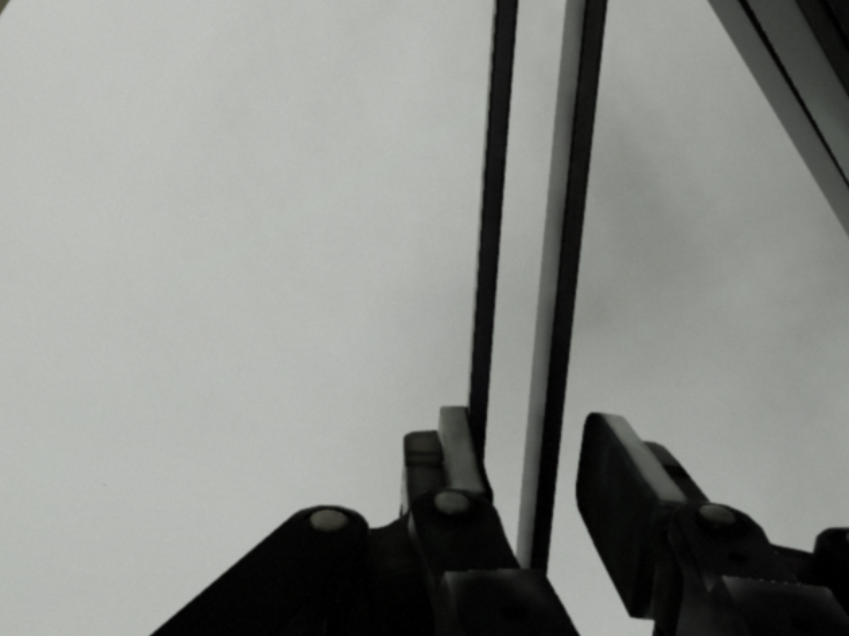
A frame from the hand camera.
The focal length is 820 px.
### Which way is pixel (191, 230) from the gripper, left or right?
Measured against the claw, pixel (191, 230) lies left.

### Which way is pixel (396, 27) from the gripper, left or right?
Measured against the claw, pixel (396, 27) lies left.

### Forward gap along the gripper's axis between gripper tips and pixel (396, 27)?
Along the tool axis, pixel (396, 27) sits beyond the tool tip by 232 millimeters.

